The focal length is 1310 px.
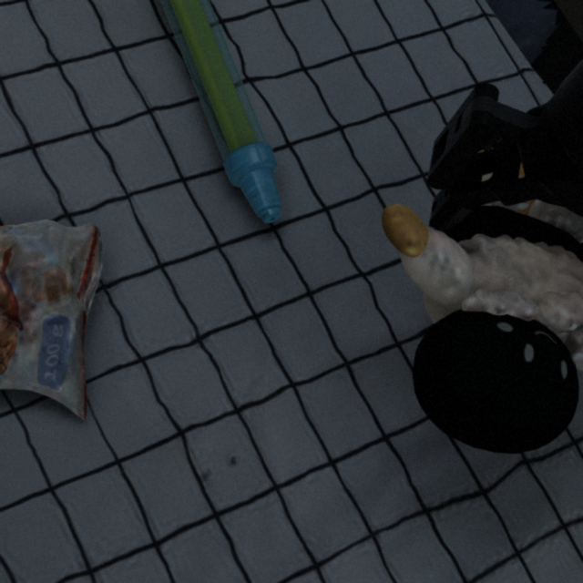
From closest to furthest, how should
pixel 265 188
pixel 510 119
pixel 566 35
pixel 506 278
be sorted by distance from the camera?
pixel 510 119 → pixel 506 278 → pixel 265 188 → pixel 566 35

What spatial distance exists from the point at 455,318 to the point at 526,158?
0.085m

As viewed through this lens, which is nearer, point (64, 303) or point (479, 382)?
point (479, 382)

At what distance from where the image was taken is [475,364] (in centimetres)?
62.4

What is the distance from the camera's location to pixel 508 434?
0.634m

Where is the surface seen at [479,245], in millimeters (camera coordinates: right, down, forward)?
(95, -23, 663)

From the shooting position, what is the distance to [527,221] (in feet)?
2.229

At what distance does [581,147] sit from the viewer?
22.81 inches

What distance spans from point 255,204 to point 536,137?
205 millimetres

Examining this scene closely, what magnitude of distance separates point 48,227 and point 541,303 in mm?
256

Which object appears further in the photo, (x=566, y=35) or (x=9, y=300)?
(x=566, y=35)

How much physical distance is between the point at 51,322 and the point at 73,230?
0.053 meters

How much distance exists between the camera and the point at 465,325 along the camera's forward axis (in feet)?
2.085

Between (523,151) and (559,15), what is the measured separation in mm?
1170

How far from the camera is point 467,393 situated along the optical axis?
625 mm

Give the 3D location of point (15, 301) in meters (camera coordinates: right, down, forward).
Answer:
(-0.142, 0.005, 0.674)

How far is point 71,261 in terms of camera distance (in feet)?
2.264

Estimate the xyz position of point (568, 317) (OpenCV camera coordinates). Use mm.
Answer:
(137, 13, 646)

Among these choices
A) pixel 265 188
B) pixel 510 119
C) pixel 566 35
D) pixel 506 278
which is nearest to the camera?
pixel 510 119

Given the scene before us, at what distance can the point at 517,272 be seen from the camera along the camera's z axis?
2.139ft

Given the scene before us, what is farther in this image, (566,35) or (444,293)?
(566,35)

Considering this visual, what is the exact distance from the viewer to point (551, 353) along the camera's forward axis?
2.097ft
